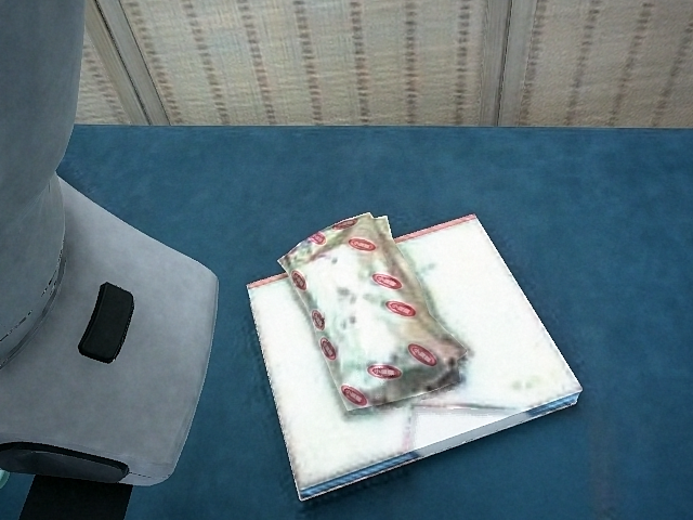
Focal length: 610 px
Taking depth into account, pixel (x=326, y=178) and pixel (x=35, y=407) are 468 mm apart.
The straight-line distance between pixel (x=290, y=387) and pixel (x=237, y=56) is 449 mm.
The camera is separated from pixel (x=275, y=144) by 626 mm.
